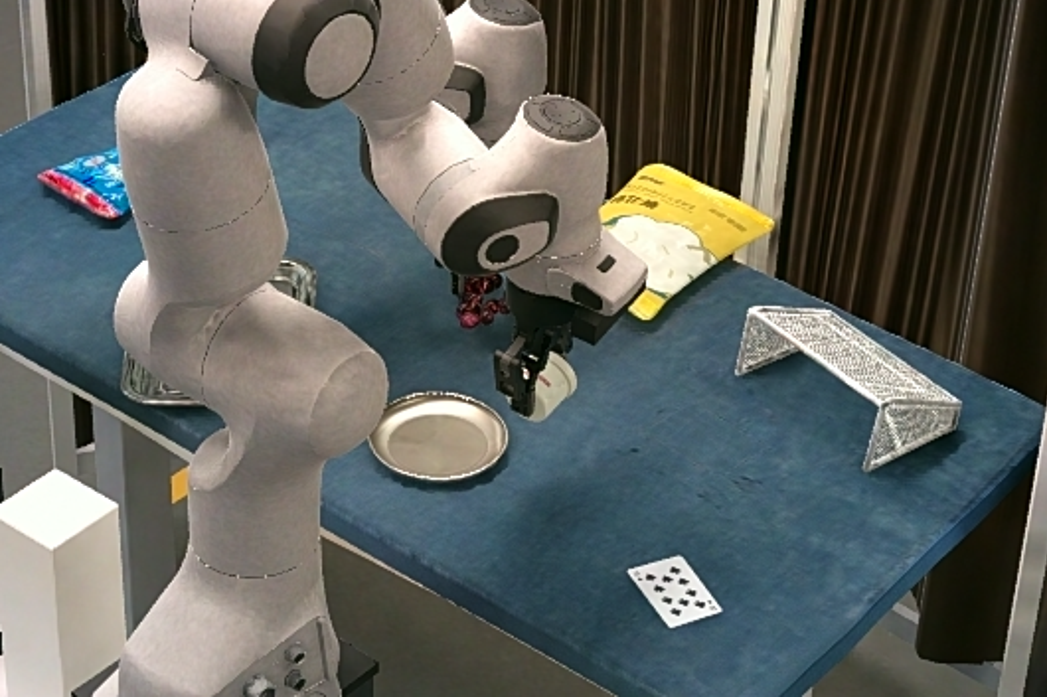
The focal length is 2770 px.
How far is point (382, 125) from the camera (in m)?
2.379
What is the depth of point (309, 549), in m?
2.333
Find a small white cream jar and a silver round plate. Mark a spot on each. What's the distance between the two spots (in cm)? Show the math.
Small white cream jar: pixel (550, 382), depth ≈ 259.0 cm
Silver round plate: pixel (403, 431), depth ≈ 271.8 cm
Difference across the image ≈ 15.7 cm
Depth difference = 271.8 - 259.0 = 12.8 cm
Distance = √(difference across the image² + depth difference²) = √(15.7² + 12.8²) = 20.3 cm
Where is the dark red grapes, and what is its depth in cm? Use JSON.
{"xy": [473, 301], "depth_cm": 282.3}
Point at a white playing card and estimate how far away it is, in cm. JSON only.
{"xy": [672, 589], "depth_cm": 254.3}
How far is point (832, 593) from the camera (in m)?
2.554
